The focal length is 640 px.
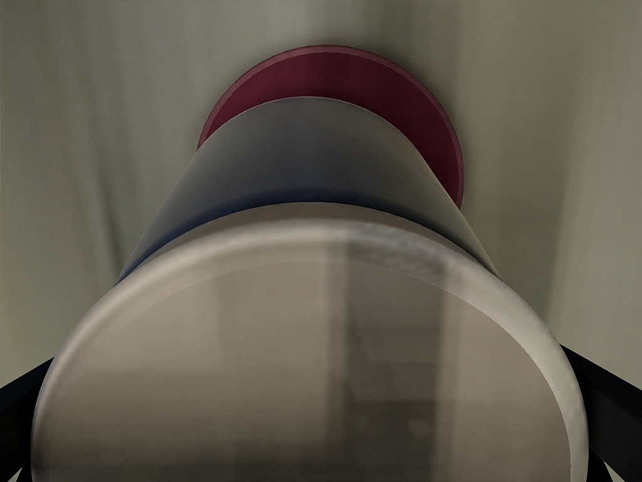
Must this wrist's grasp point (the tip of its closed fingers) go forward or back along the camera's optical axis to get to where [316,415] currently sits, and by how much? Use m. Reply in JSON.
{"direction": "back", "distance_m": 0.030}

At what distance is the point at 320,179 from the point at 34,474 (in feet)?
0.194

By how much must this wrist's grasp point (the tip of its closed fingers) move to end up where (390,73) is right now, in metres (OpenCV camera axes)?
(0.024, -0.077, 0.090)

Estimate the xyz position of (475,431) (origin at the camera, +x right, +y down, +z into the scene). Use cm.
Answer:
(2.1, 2.6, 8.7)

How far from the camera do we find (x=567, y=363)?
0.087 m

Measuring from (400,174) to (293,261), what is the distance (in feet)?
0.147

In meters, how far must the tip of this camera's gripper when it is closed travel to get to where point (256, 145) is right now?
0.045

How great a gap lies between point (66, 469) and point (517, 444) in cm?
6.2

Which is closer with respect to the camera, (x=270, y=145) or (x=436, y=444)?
(x=436, y=444)

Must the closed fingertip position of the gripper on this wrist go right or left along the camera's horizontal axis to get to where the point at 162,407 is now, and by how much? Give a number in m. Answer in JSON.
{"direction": "left", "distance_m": 0.019}

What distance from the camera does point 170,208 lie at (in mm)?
115

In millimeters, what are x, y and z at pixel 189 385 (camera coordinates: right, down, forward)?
(-17, 19, 83)

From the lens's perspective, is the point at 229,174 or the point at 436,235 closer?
the point at 436,235

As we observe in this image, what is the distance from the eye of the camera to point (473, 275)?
3.15 inches

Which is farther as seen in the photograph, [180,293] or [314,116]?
[314,116]

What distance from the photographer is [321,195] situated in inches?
3.73

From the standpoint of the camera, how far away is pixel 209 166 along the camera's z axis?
126 mm

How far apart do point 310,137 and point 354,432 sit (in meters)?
0.061

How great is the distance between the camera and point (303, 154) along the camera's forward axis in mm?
114

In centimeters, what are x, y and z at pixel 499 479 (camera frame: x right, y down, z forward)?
(2.5, 3.4, 9.0)

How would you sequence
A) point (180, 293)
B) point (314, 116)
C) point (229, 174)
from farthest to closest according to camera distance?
point (314, 116) > point (229, 174) > point (180, 293)

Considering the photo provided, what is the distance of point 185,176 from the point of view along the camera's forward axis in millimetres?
139

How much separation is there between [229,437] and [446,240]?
4.1cm

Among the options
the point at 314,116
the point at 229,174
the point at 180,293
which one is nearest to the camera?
the point at 180,293

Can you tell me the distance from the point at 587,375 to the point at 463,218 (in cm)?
3.9

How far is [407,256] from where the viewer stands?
0.256 ft

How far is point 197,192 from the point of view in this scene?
0.111 m
